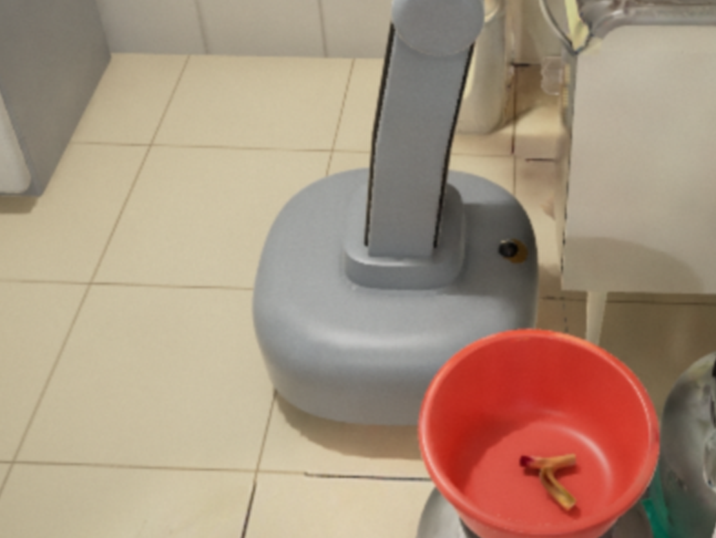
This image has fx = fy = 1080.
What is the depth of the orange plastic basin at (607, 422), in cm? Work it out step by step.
Physical span ≈ 31.5 cm
Edges: (455, 353), (619, 517)
Span in pixels = √((619 − 455)² + (517 − 353)²) = 232 px
Depth = focal length × physical span ÷ span in pixels = 1080 × 31.5 ÷ 232 = 146.6 cm
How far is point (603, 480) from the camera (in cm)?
152.7
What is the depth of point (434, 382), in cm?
147.6
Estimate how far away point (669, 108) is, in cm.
182.9
